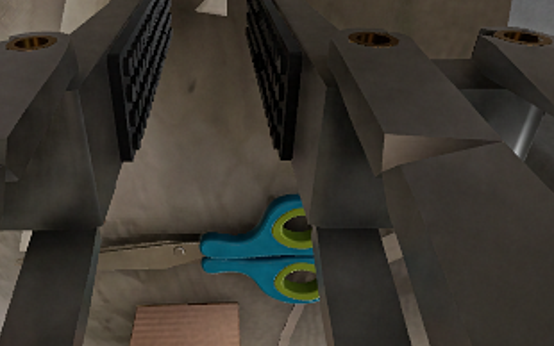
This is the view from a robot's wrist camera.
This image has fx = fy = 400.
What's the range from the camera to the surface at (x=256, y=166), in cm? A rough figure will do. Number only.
18
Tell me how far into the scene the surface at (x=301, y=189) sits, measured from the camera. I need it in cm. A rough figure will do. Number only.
7
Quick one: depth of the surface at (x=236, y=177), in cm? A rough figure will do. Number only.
18
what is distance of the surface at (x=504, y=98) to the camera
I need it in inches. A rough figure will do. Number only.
2
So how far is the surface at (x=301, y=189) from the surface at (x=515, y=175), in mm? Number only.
39
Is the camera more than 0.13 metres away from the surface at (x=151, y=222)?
yes
